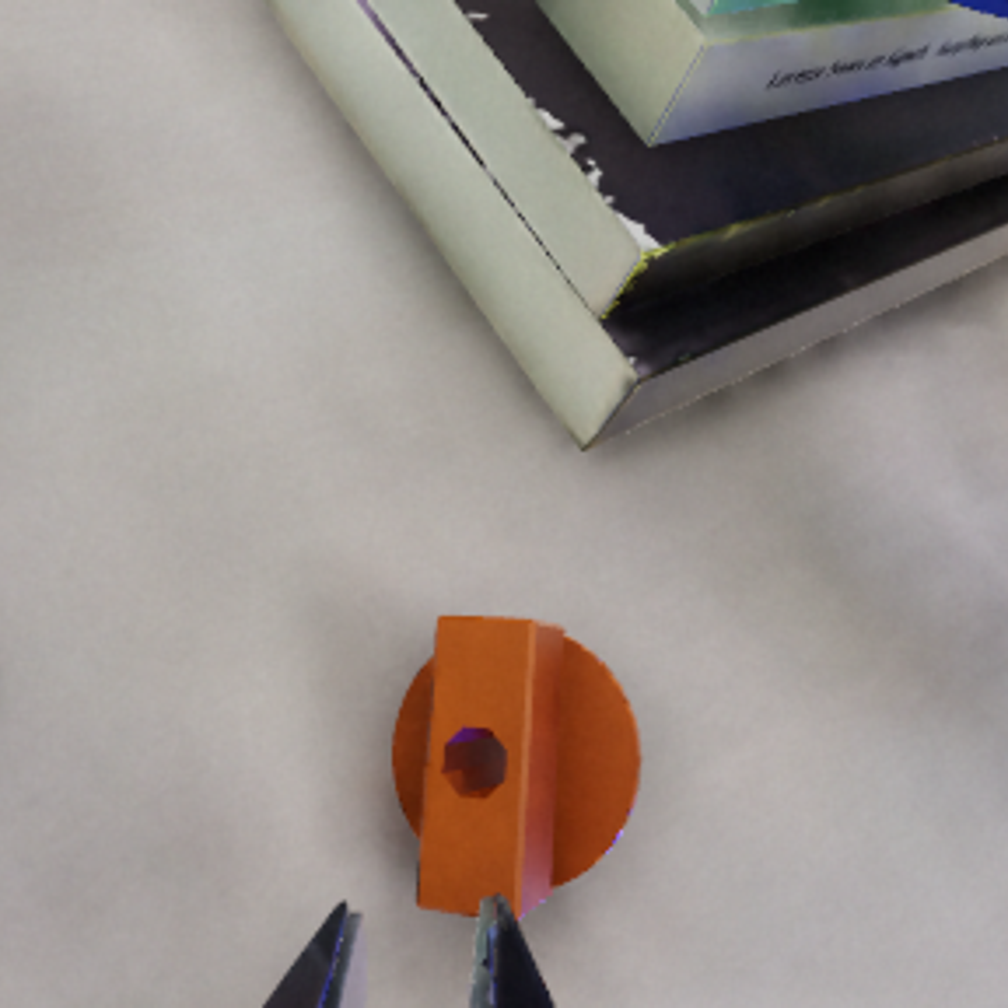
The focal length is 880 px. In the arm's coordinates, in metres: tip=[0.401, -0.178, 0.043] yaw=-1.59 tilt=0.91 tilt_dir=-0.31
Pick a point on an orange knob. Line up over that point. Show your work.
Orange knob: pixel (512, 768)
Going straight down, the gripper lands at: (347, 938)
Offset right in the image ≈ 0.018 m
Offset up in the image ≈ 0.020 m
Image right, in the arm's axes = (cos(yaw), sin(yaw)) = (cos(-1.59), sin(-1.59)) = (-0.019, -1.000)
Image up, in the arm's axes = (-sin(yaw), cos(yaw)) = (1.000, -0.019)
Move = offset right × image right + offset up × image up = 0.018 × (-0.019, -1.000) + 0.020 × (1.000, -0.019) = (0.020, -0.018) m
New position = tip + move = (0.401, -0.178) + (0.020, -0.018) = (0.421, -0.196) m
Length of the move = √(0.020² + (-0.018)²) = 0.027 m
Lined up before moving (within 0.02 m)? 0.027 ≥ 0.02, so no
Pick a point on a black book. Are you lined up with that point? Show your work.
Black book: pixel (568, 169)
Going straight down, the gripper lands at: (347, 938)
Offset right in the image ≈ 0.029 m
Offset up in the image ≈ 0.126 m
Image right, in the arm's axes = (cos(yaw), sin(yaw)) = (cos(-1.59), sin(-1.59)) = (-0.019, -1.000)
Image up, in the arm's axes = (-sin(yaw), cos(yaw)) = (1.000, -0.019)
Move = offset right × image right + offset up × image up = 0.029 × (-0.019, -1.000) + 0.126 × (1.000, -0.019) = (0.125, -0.031) m
New position = tip + move = (0.401, -0.178) + (0.125, -0.031) = (0.526, -0.209) m
Length of the move = √(0.125² + (-0.031)²) = 0.129 m
Lined up (within 0.02 m)? 0.129 ≥ 0.02, so no
